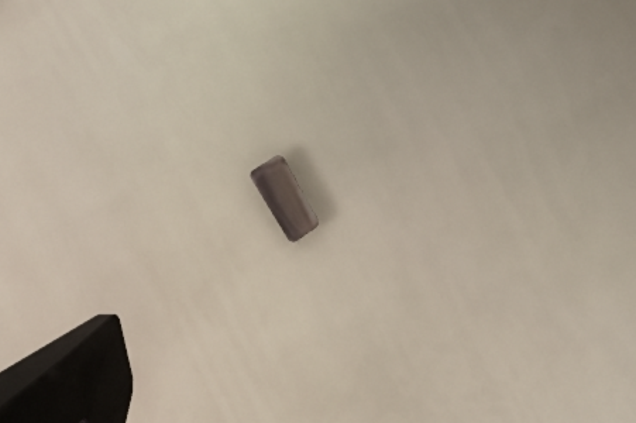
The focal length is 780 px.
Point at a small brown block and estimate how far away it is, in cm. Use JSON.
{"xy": [302, 219], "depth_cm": 18.6}
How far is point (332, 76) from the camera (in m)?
0.19
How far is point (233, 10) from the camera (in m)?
0.20
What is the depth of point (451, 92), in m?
0.19
